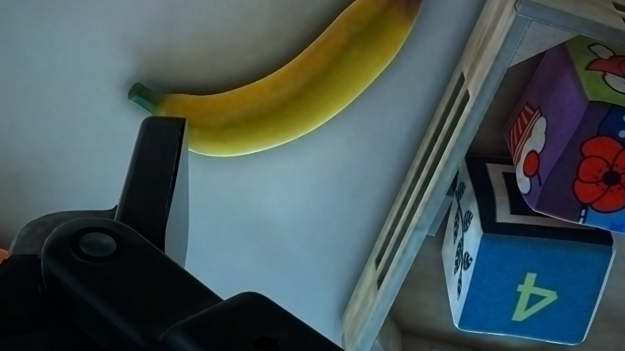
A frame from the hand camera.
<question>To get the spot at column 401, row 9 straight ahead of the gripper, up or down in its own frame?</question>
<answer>Down.</answer>
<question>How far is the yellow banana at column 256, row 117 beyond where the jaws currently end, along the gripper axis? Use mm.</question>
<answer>About 359 mm.</answer>
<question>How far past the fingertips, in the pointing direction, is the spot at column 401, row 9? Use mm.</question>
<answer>About 351 mm.</answer>
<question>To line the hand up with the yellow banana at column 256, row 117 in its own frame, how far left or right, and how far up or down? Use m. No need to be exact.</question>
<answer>Left by 0.04 m, down by 0.15 m.</answer>
